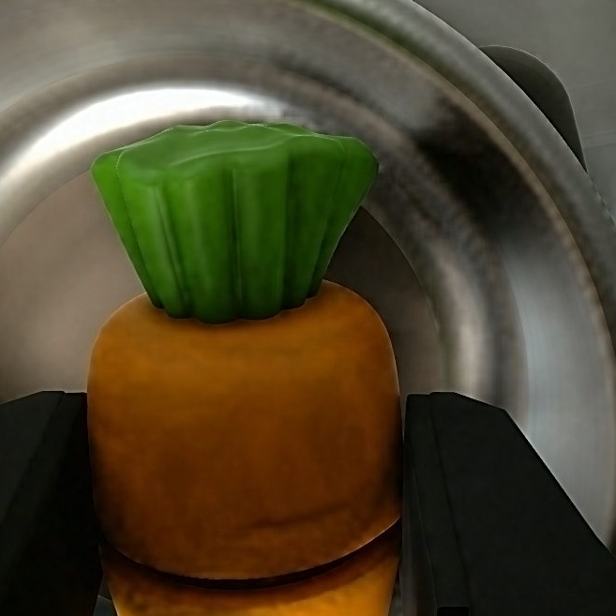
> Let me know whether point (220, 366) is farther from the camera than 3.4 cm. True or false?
true
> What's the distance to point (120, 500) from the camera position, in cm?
The distance between the lens and point (120, 500) is 9.0 cm.
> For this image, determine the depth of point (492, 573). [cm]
In this image, the depth of point (492, 573) is roughly 7.3 cm.
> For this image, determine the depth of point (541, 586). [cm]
In camera coordinates, point (541, 586) has a depth of 7.1 cm.
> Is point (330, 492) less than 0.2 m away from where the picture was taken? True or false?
true
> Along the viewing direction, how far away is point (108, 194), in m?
Looking through the camera, point (108, 194) is about 0.089 m away.
